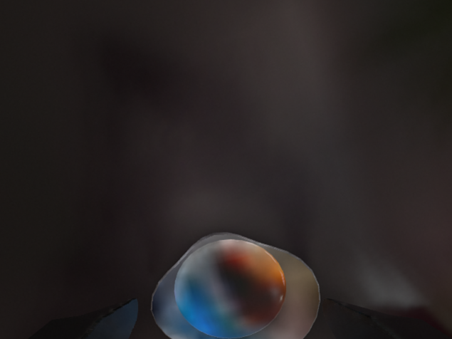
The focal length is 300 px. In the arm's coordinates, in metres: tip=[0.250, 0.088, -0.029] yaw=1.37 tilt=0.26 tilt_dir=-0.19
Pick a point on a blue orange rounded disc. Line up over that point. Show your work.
Blue orange rounded disc: pixel (234, 303)
Where the gripper would land: (229, 295)
Error right in the image ≈ 0.002 m
Error up in the image ≈ -0.004 m
Image right, in the arm's axes = (cos(yaw), sin(yaw)) = (cos(1.37), sin(1.37)) = (0.199, 0.980)
Image up, in the arm's axes = (-sin(yaw), cos(yaw)) = (-0.980, 0.199)
Move = error right × image right + error up × image up = 0.002 × (0.199, 0.980) + (-0.004) × (-0.980, 0.199) = (0.004, 0.001) m
Goal = tip + move = (0.250, 0.088) + (0.004, 0.001) = (0.254, 0.089) m
Length of the move = √(0.004² + 0.001²) = 0.004 m
Lined up before the move (within 0.02 m)? 0.004 < 0.02, so yes
